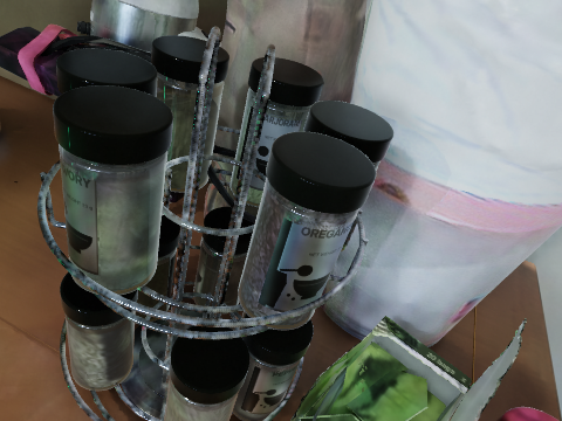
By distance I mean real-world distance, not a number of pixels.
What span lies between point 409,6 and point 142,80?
160 mm

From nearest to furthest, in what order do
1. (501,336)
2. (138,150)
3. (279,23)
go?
(138,150) < (279,23) < (501,336)

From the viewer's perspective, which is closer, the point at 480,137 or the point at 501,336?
the point at 480,137

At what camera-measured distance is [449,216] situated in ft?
0.939

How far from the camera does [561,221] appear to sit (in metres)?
0.293

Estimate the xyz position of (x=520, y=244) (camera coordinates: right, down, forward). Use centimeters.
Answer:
(17.2, 2.5, 30.2)

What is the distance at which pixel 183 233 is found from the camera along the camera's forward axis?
0.710ft

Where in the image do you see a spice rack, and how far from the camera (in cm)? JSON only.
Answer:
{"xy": [153, 391], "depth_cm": 30.7}

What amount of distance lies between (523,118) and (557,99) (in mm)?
18

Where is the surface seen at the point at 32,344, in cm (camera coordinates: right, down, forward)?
(-19.5, 10.5, 32.1)

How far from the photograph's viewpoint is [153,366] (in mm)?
321

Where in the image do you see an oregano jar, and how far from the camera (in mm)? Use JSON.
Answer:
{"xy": [302, 201], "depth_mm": 161}

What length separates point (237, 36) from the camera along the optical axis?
0.327m

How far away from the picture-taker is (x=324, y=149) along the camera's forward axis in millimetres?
179

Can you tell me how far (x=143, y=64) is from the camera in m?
0.206

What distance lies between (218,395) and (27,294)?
230 millimetres

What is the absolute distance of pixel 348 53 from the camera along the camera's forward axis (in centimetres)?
36.2

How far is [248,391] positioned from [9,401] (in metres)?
0.168

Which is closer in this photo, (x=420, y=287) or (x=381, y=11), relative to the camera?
(x=381, y=11)
